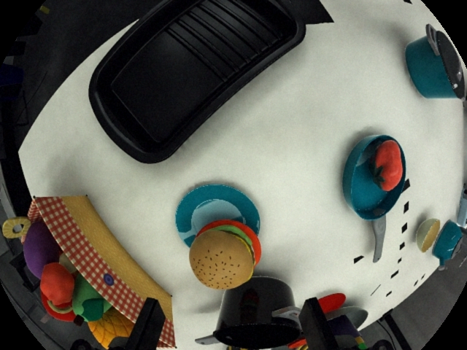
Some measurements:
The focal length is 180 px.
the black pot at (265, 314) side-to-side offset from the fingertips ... Right by 0.04 meters
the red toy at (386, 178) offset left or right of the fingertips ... Right by 0.18 meters
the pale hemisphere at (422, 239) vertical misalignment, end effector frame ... Down by 0.07 meters
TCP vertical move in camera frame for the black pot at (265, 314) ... Down
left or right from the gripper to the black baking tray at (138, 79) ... Left
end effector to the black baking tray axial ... 0.12 meters
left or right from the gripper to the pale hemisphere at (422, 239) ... Right
